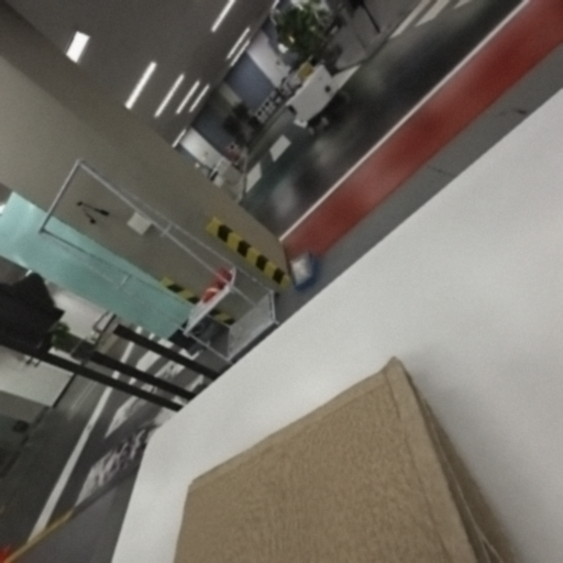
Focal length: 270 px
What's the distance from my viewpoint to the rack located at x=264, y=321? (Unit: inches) ~81.2 inches
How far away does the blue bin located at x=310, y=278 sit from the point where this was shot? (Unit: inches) ~77.0 inches
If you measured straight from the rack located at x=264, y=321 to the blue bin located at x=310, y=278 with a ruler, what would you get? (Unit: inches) ~18.9 inches
